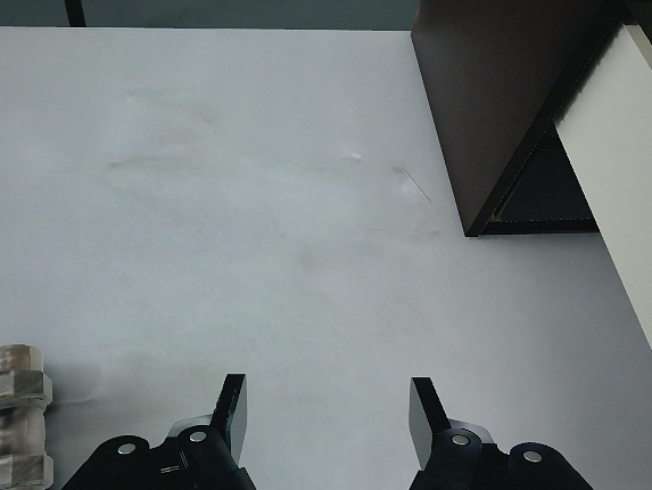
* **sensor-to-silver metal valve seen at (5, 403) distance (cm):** 29
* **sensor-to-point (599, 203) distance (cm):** 28
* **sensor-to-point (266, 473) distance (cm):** 32
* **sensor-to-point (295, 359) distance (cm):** 35
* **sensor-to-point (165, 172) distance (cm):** 42
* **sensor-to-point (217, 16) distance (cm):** 168
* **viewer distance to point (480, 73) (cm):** 38
